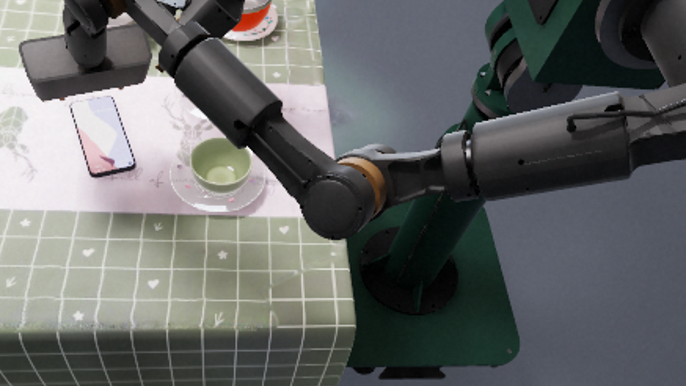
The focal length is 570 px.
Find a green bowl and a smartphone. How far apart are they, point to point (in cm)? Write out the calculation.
Green bowl: at (229, 173), depth: about 88.8 cm
Smartphone: at (96, 135), depth: about 89.4 cm
Offset in the image plane: about 21.7 cm
Depth offset = 89.4 - 88.8 = 0.6 cm
Distance = sqrt(offset in the image plane^2 + depth offset^2) = sqrt(21.7^2 + 0.6^2) = 21.7 cm
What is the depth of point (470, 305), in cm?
140.8
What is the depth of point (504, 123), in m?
0.500
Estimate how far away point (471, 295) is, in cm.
142.3
